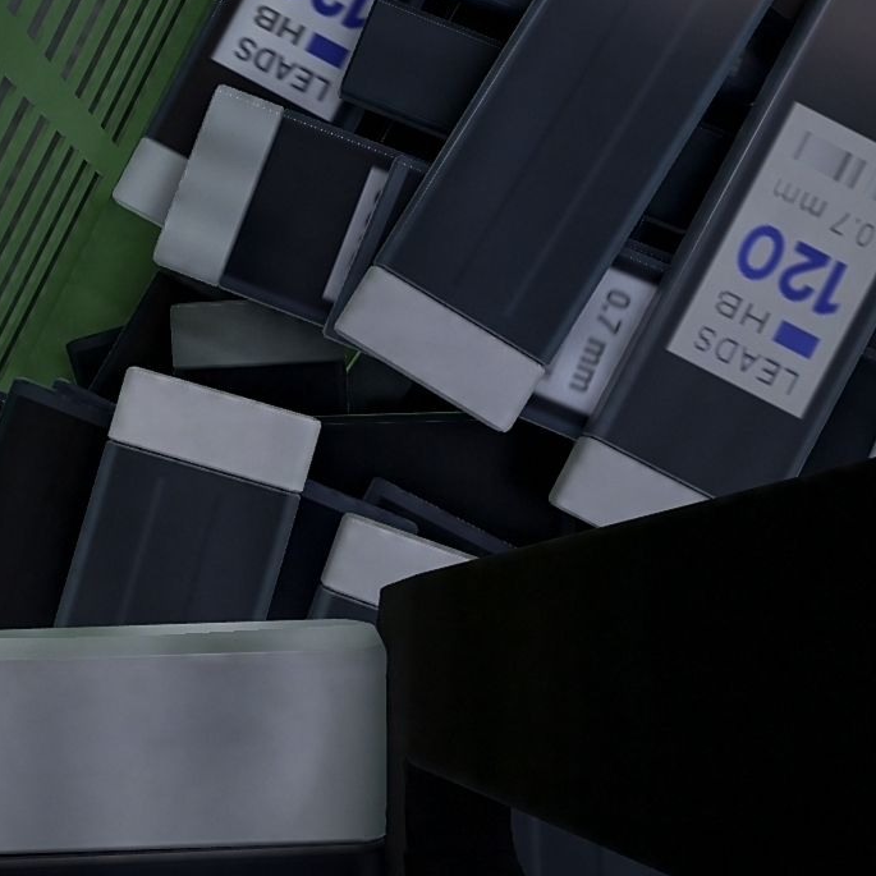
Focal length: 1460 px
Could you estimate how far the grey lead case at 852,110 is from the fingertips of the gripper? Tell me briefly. I estimate 18.0 centimeters.
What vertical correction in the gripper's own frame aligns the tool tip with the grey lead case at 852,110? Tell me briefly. Go 3.5 centimeters up.
